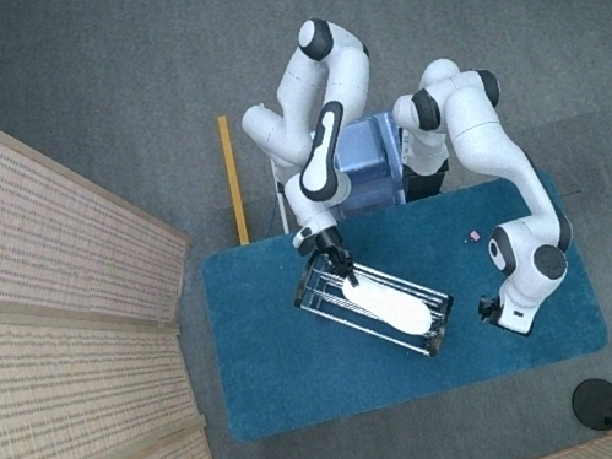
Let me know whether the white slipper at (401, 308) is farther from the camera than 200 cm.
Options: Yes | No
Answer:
No
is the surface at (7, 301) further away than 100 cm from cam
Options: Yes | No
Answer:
Yes
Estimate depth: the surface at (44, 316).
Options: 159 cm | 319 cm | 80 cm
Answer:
159 cm
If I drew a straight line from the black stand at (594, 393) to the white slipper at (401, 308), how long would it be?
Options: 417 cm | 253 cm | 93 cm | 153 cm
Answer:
153 cm
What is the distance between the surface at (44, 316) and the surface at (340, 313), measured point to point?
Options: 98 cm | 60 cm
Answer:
98 cm
